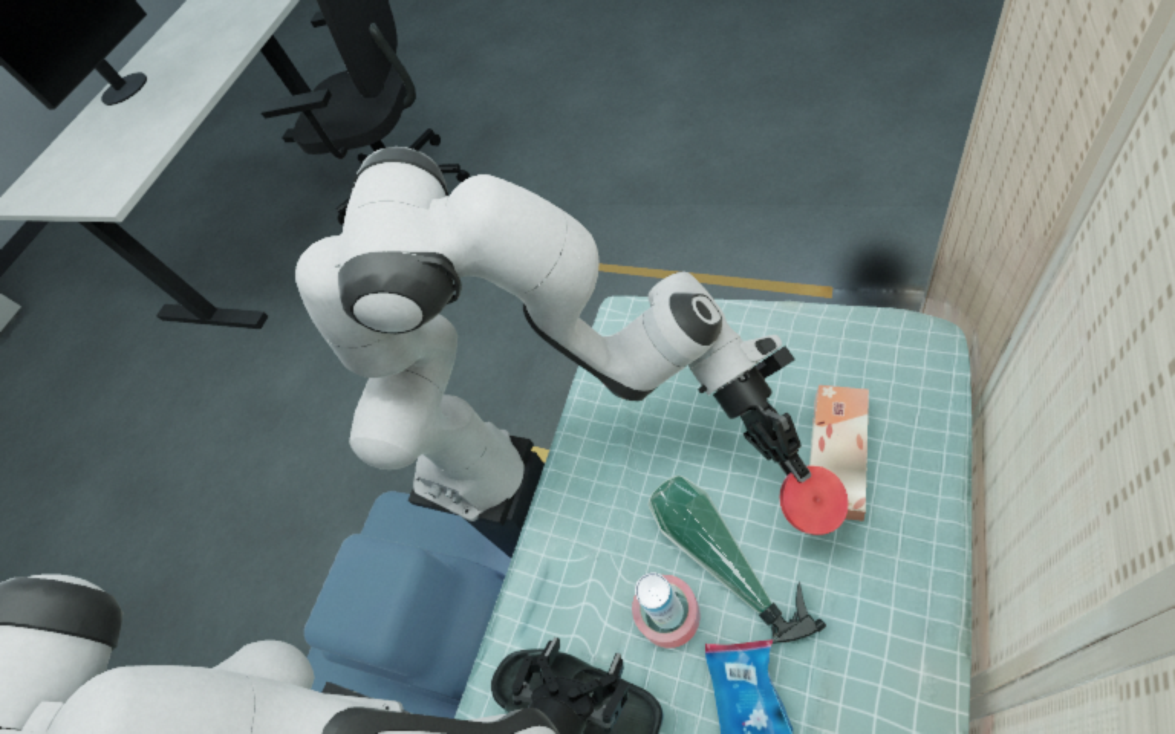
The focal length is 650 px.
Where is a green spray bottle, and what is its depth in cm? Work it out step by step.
Position in the image: (701, 540)
Edge pixels: (658, 486), (769, 597)
Size in the image = sqrt((769 - 658)^2 + (597 - 486)^2) = 157 px
Real size: about 23.7 cm
Depth = focal length * real size / size in the image = 650 * 23.7 / 157 = 98.1 cm
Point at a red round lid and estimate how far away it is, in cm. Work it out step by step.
Position in the image: (828, 494)
Edge pixels: (806, 480), (825, 533)
Size in the image = sqrt((825 - 806)^2 + (533 - 480)^2) = 56 px
Real size: about 7.7 cm
Depth = focal length * real size / size in the image = 650 * 7.7 / 56 = 89.4 cm
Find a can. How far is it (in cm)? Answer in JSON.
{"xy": [663, 594], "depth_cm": 92.3}
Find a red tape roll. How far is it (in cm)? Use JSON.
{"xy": [681, 586], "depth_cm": 101.7}
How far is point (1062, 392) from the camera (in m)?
0.75
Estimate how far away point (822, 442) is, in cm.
108.4
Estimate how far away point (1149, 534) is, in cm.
52.3
